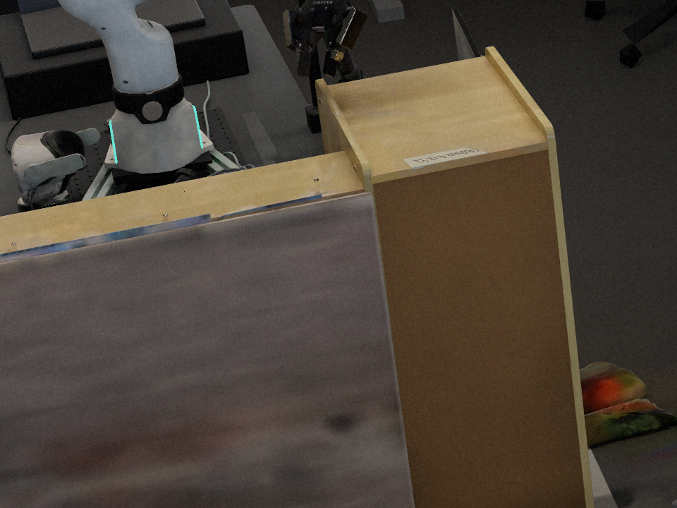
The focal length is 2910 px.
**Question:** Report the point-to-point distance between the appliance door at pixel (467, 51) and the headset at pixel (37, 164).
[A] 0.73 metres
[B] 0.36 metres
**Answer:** A

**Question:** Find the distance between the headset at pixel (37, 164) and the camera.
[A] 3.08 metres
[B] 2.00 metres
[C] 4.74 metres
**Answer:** C

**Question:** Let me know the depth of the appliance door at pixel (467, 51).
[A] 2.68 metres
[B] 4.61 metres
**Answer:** B

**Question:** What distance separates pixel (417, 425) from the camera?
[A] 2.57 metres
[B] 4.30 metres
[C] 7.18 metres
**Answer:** B

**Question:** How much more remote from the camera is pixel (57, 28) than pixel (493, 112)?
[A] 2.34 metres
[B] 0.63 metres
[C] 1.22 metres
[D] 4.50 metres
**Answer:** C

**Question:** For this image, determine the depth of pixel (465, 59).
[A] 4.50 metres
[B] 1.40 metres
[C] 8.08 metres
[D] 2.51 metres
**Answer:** A

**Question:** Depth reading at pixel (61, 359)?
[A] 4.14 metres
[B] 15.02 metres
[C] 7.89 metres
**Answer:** A

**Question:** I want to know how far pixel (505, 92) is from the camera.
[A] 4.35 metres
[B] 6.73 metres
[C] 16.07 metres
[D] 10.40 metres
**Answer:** A

